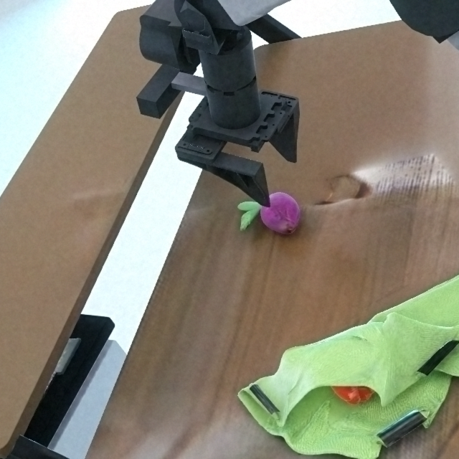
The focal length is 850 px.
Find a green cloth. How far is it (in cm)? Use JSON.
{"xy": [408, 385], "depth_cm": 81.8}
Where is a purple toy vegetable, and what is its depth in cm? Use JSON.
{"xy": [277, 215], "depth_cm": 104.2}
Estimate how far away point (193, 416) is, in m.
0.92
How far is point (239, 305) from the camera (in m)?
1.01
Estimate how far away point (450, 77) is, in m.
1.18
